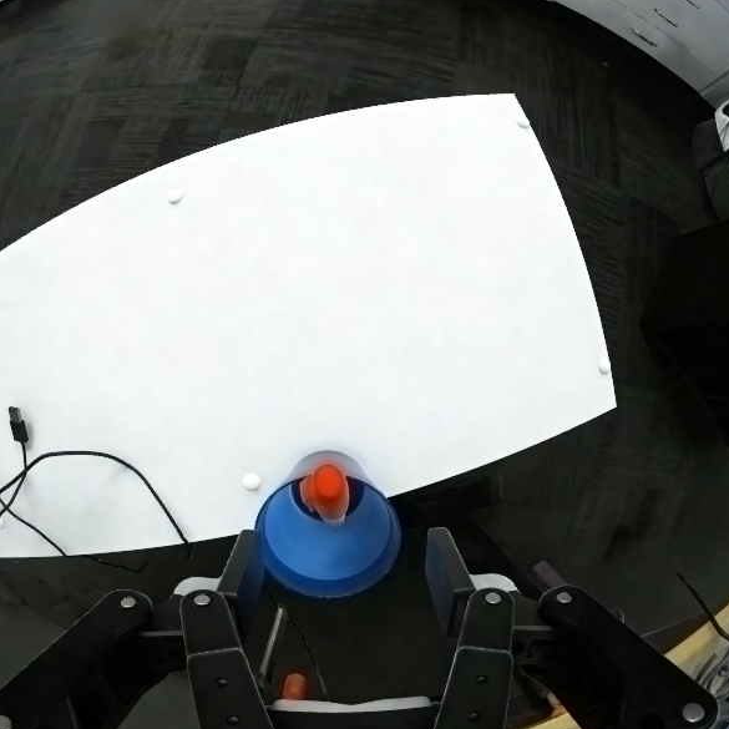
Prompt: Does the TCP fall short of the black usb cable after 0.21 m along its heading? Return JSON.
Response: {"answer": false}

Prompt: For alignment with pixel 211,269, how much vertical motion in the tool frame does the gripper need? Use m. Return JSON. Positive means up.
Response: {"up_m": 0.120}

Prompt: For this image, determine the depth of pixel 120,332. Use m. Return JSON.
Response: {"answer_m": 0.260}

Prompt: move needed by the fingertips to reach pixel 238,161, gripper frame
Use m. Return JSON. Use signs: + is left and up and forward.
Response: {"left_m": 0.079, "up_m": 0.207, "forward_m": 0.154}

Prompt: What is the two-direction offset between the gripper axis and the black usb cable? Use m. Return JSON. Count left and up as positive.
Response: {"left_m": 0.278, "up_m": 0.008}

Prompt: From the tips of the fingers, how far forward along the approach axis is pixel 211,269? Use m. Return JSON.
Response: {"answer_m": 0.147}

